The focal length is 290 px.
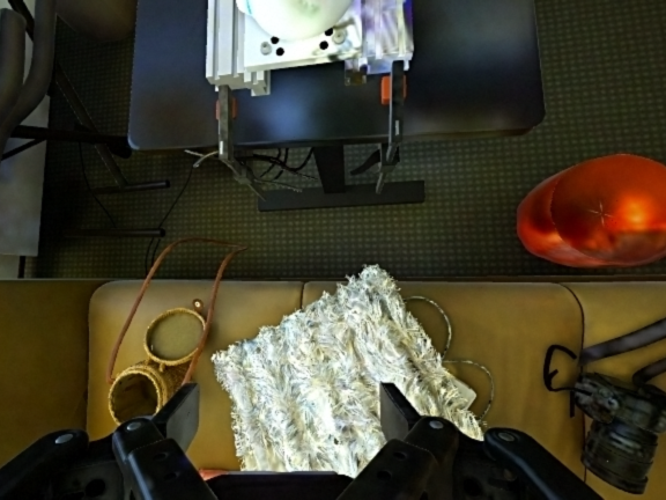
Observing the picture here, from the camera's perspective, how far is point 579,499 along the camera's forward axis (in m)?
0.07

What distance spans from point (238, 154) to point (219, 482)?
0.49 m

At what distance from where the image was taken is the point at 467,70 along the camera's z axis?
1.428 ft

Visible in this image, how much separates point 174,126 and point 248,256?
0.76 metres

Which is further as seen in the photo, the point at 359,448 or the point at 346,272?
the point at 346,272

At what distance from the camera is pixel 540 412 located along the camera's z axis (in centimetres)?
64.9

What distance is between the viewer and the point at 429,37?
0.44 metres

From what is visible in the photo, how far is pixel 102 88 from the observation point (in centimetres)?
128.2

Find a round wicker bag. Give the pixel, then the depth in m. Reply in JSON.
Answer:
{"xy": [176, 329], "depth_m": 0.637}

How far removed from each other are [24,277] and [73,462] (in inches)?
69.51

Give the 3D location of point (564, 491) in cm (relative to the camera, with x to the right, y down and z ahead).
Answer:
(5.2, 5.5, 7.5)

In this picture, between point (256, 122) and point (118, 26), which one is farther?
point (118, 26)

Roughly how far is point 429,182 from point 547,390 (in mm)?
745

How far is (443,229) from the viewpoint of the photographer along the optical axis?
1.14m

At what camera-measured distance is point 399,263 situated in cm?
113.4

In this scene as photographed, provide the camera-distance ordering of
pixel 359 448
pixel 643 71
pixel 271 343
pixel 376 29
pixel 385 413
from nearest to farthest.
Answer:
1. pixel 385 413
2. pixel 376 29
3. pixel 359 448
4. pixel 271 343
5. pixel 643 71

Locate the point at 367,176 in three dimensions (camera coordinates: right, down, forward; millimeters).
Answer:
(120, -288, 1175)

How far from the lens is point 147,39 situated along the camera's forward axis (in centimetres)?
46.6
